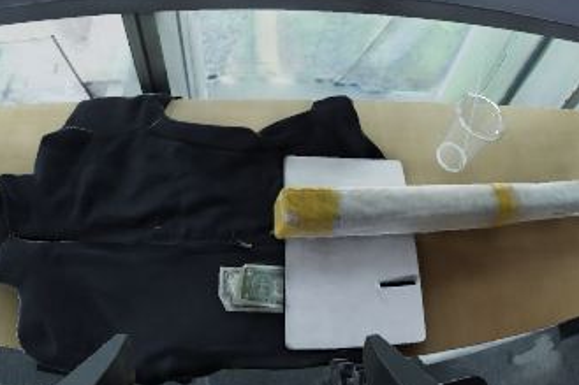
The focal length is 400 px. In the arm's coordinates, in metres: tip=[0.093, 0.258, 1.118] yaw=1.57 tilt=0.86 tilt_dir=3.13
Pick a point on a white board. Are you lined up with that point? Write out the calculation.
White board: at (331, 289)
Where the gripper would land, going straight down: (243, 376)
Offset right in the picture ~ 0.121 m
Offset up in the picture ~ 0.112 m
Picture right, in the arm's axes = (cos(yaw), sin(yaw)) = (cos(1.57), sin(1.57)) = (0.001, 1.000)
Picture up, in the arm's axes = (-sin(yaw), cos(yaw)) = (-1.000, 0.001)
Move = offset right * picture right + offset up * picture up = 0.121 * (0.001, 1.000) + 0.112 * (-1.000, 0.001) = (-0.112, 0.121) m
Goal = tip + move = (0.093, 0.258) + (-0.112, 0.121) = (-0.019, 0.379) m
Length of the move = sqrt((-0.112)**2 + 0.121**2) = 0.165 m
Lined up (within 0.02 m)? 0.165 >= 0.02, so no
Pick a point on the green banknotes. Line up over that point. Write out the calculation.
Green banknotes: at (256, 296)
Where the gripper would land, going straight down: (243, 376)
Offset right in the picture ~ 0.016 m
Offset up in the picture ~ 0.103 m
Picture right, in the arm's axes = (cos(yaw), sin(yaw)) = (cos(1.57), sin(1.57)) = (0.001, 1.000)
Picture up, in the arm's axes = (-sin(yaw), cos(yaw)) = (-1.000, 0.001)
Move = offset right * picture right + offset up * picture up = 0.016 * (0.001, 1.000) + 0.103 * (-1.000, 0.001) = (-0.103, 0.016) m
Goal = tip + move = (0.093, 0.258) + (-0.103, 0.016) = (-0.010, 0.274) m
Length of the move = sqrt((-0.103)**2 + 0.016**2) = 0.104 m
Lined up to begin with (within 0.02 m)? 0.104 >= 0.02, so no
